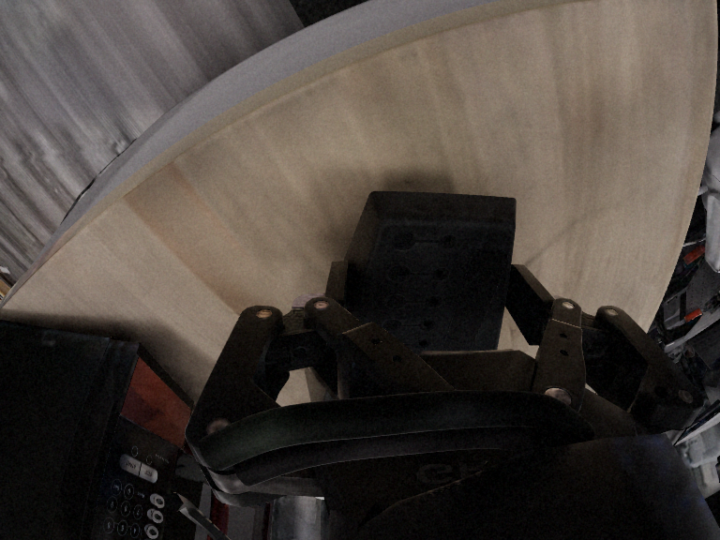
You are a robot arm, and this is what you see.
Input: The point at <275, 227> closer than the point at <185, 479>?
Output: yes
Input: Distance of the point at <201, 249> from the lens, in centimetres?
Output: Depth: 18.1 centimetres.
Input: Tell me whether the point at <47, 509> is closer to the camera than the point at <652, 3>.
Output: no
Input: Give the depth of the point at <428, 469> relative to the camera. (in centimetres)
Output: Its depth is about 6.1 centimetres.
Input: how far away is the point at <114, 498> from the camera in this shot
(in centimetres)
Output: I'd estimate 15.3 centimetres.
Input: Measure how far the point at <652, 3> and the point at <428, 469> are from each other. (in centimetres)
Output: Roughly 18.8 centimetres.
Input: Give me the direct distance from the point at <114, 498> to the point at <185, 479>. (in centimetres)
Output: The distance is about 10.9 centimetres.
